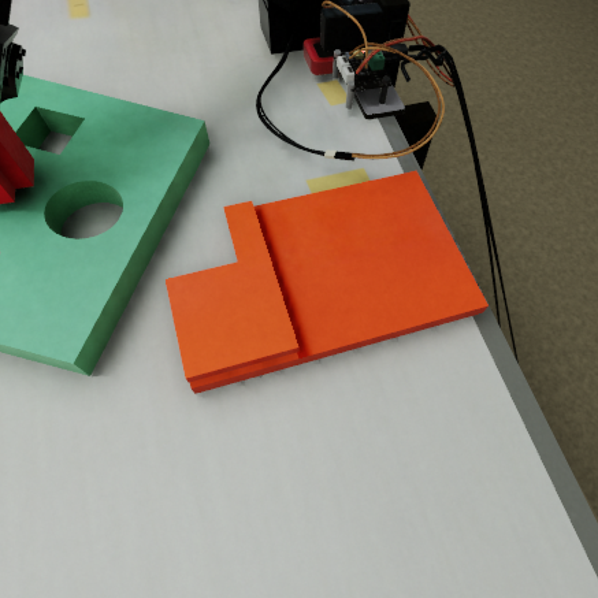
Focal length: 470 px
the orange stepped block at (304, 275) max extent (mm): 172
